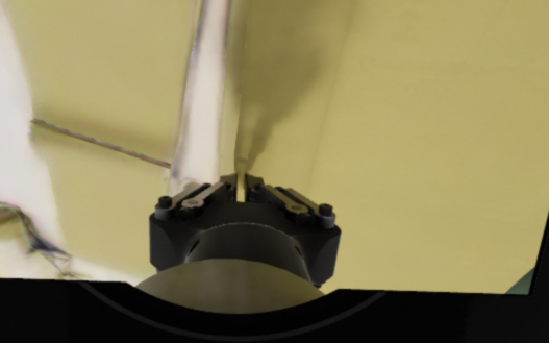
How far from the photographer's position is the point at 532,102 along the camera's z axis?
246 mm

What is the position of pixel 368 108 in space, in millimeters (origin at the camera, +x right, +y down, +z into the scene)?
(79, -57, 252)

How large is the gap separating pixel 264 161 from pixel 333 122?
2.97 inches

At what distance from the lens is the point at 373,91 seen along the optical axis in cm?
24.2

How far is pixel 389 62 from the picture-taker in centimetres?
22.7

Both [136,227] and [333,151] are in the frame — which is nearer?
[333,151]

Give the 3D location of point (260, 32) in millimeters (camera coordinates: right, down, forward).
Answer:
(-12, -98, 181)

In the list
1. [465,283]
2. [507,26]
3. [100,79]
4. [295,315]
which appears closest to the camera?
[295,315]

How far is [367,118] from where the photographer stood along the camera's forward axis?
0.26 meters

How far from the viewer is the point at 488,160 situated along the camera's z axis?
0.919 feet

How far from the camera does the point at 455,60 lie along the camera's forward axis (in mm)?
227

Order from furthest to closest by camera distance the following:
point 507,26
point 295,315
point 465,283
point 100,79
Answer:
point 465,283
point 100,79
point 507,26
point 295,315

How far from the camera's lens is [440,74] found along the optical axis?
233mm

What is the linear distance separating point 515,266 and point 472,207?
4.47 inches

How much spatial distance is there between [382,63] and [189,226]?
20.2cm

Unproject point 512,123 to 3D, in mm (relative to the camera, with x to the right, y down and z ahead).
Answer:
(192, -42, 257)

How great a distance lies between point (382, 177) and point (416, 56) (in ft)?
0.40

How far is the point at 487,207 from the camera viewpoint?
12.42 inches

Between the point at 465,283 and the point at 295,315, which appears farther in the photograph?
the point at 465,283

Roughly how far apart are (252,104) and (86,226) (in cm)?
40.3

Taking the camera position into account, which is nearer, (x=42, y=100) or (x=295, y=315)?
(x=295, y=315)

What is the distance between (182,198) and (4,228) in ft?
1.69

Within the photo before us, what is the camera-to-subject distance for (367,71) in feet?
0.76
